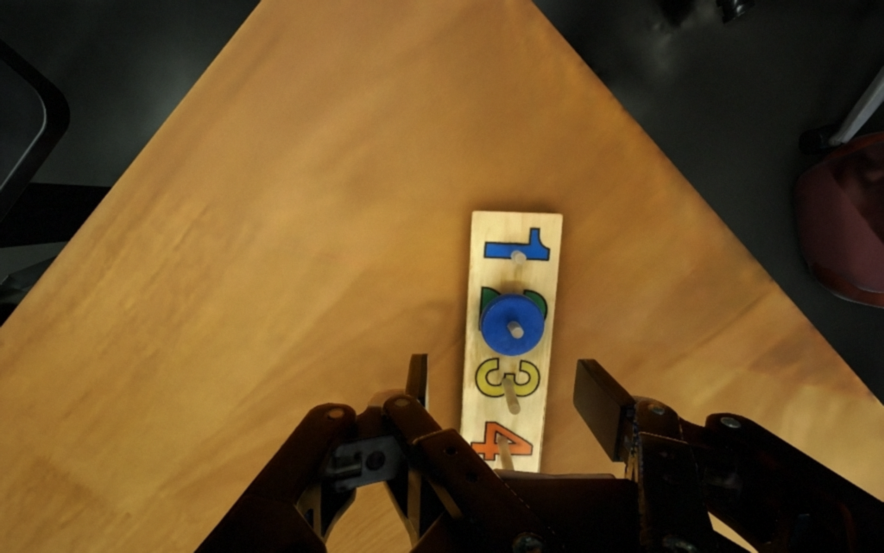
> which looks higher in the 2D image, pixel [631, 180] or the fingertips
Pixel [631, 180].
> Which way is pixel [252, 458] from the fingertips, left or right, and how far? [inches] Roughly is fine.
Left by 6in.
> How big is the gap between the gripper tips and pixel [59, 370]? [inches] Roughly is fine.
11in.
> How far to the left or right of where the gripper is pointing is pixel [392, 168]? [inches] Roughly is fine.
Left by 2in.
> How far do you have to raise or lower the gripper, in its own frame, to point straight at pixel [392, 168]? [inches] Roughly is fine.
Up by 4in.
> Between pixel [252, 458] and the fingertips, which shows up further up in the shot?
The fingertips.
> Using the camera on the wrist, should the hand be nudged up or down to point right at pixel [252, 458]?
Down.
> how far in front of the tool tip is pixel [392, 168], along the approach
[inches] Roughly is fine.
3in.
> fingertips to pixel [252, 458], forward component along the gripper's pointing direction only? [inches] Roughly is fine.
3in.
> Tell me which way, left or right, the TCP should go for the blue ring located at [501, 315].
Right.
